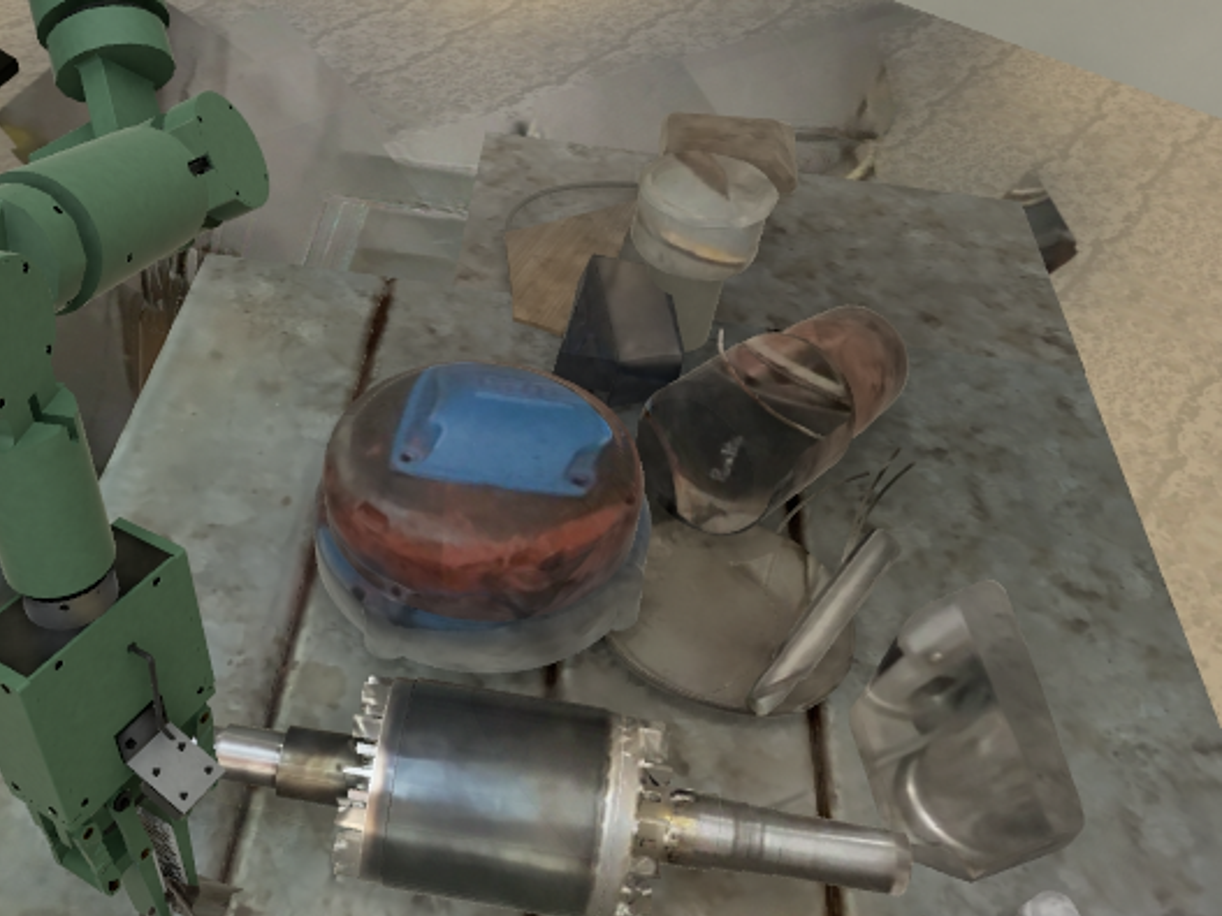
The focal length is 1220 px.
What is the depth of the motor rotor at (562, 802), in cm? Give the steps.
Actual size ≈ 12.3 cm
Endpoints: (543, 915), (579, 703)
Size in the image = √((579 − 543)² + (915 − 703)²) = 215 px
Distance from the camera = focal length × actual size / size in the image = 1220 × 12.3 / 215 = 69.8 cm
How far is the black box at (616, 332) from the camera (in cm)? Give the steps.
Actual size ≈ 11.1 cm
Endpoints: (568, 318), (683, 351)
Size in the image = √((683 − 568)² + (351 − 318)²) = 120 px
Distance from the camera = focal length × actual size / size in the image = 1220 × 11.1 / 120 = 112.8 cm
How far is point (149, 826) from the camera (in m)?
0.609
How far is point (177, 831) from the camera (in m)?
0.605
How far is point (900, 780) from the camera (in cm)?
82.5
